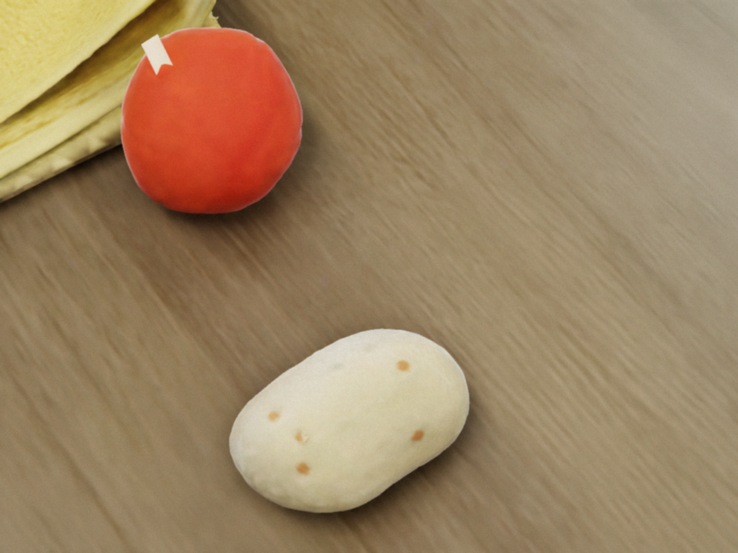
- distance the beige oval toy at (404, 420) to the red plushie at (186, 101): 0.103m
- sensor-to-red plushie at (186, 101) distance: 0.368m
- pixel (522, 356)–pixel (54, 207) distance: 0.141m
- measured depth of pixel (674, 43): 0.440m
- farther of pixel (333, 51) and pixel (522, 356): pixel (333, 51)
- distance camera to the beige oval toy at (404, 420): 0.336m
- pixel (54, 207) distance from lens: 0.407m
